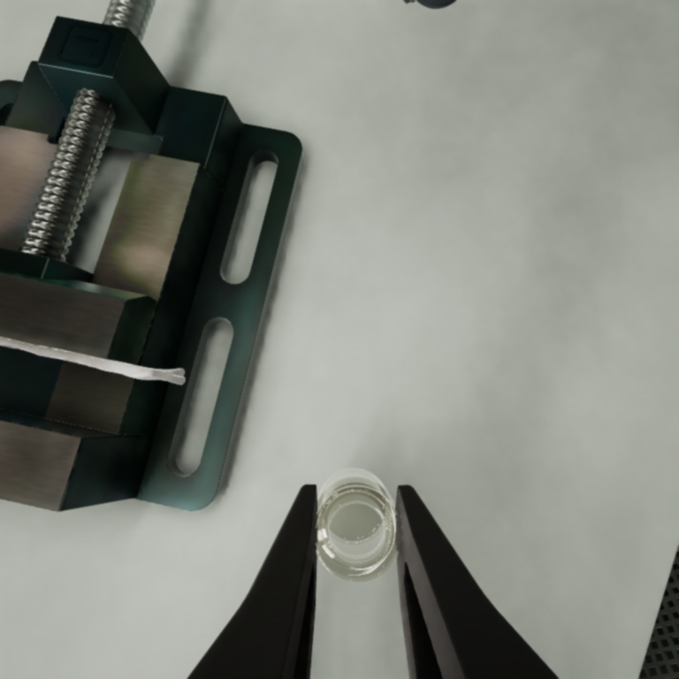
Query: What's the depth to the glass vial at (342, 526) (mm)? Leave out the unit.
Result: 116
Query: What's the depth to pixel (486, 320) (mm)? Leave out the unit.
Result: 160
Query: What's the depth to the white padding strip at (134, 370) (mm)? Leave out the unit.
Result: 107
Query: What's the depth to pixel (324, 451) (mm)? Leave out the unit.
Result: 151
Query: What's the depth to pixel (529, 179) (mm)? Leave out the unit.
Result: 172
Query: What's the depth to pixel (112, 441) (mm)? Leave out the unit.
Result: 120
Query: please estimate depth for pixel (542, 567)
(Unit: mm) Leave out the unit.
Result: 143
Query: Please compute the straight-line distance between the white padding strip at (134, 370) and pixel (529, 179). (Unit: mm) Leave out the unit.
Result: 169
